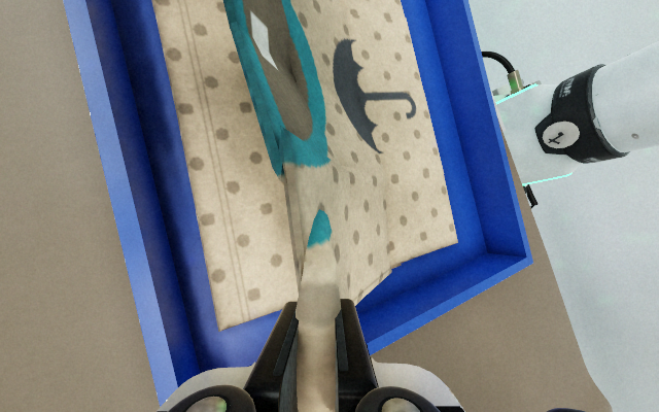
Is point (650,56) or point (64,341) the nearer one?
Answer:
point (64,341)
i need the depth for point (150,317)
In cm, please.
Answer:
9.9
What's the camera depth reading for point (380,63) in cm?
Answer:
19.3
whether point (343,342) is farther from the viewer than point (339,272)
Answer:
no
